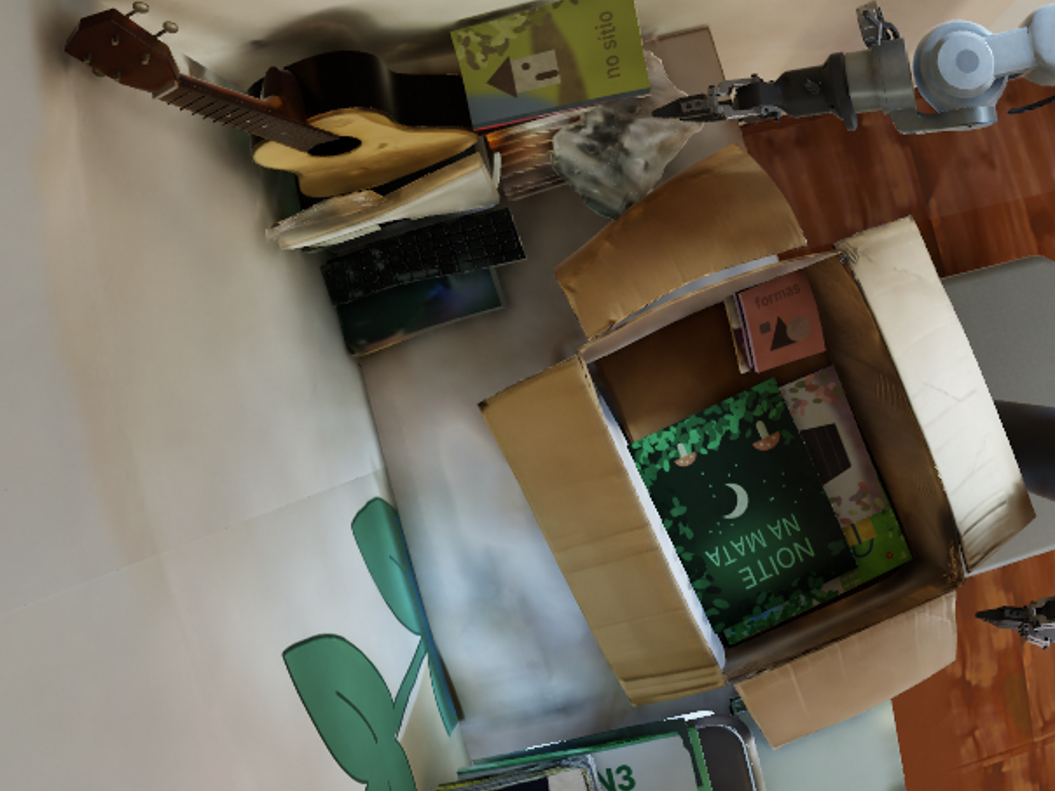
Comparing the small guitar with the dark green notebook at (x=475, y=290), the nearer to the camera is the small guitar.
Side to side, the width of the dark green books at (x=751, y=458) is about 20.7 cm.
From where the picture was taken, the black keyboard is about 109.7 cm away.
